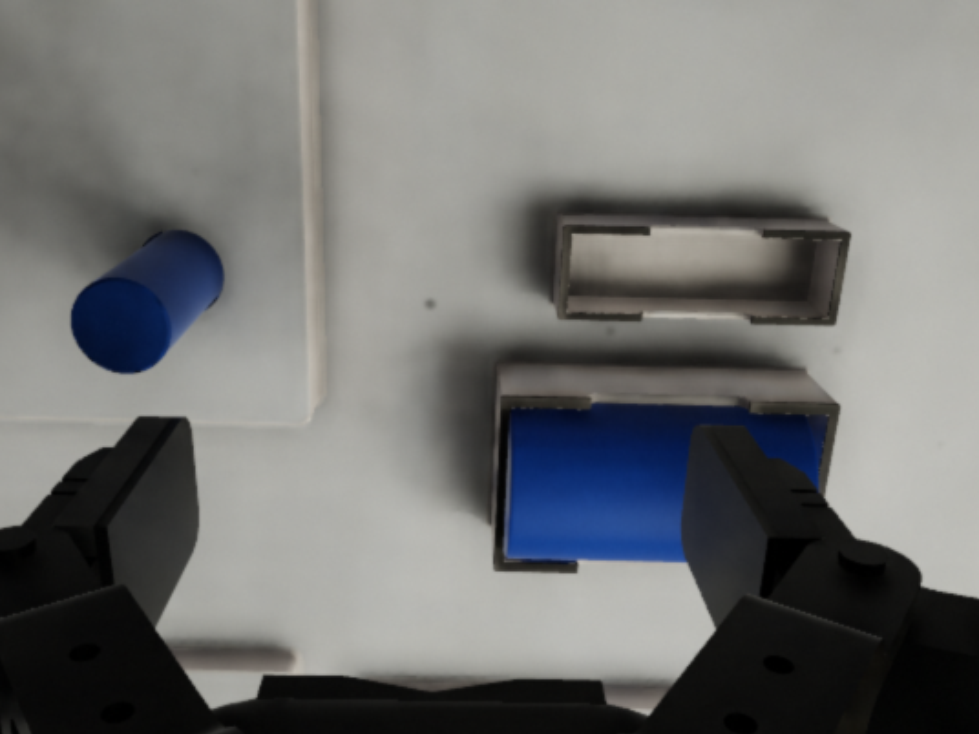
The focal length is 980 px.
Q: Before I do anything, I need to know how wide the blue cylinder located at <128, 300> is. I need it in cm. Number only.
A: 1.5
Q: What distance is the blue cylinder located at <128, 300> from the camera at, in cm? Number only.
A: 15.4
